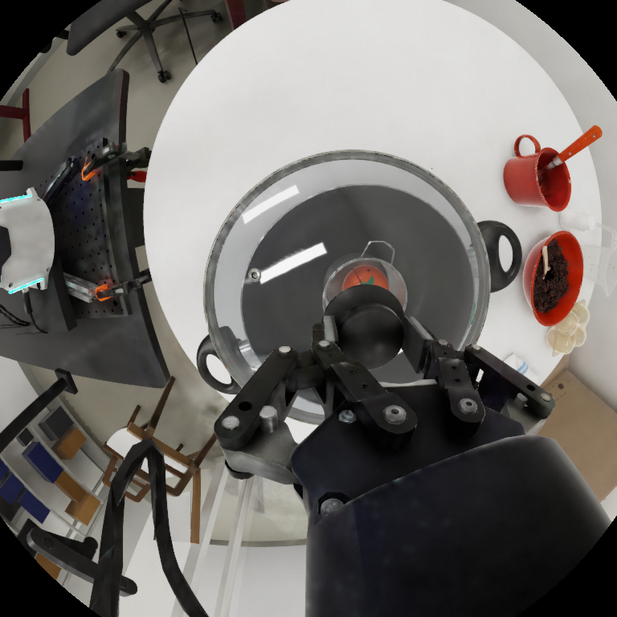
which nearer the spoon at (x=553, y=163) or the red bowl at (x=575, y=280)	spoon
the small white bottle at (x=576, y=222) z-depth (cm)	24.4
pixel (x=309, y=152)-to-swivel chair at (x=163, y=74) depth gap (cm)	42.1
